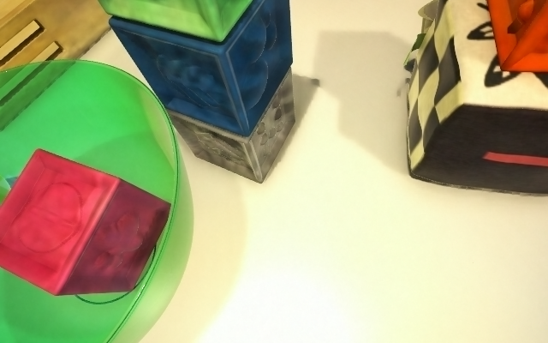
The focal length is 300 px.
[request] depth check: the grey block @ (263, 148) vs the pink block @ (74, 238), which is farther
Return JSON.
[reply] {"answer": "grey block"}
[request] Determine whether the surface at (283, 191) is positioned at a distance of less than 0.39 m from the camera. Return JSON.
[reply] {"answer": true}
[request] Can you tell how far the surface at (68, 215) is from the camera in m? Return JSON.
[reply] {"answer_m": 0.135}
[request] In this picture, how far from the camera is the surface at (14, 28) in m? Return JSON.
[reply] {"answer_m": 0.225}
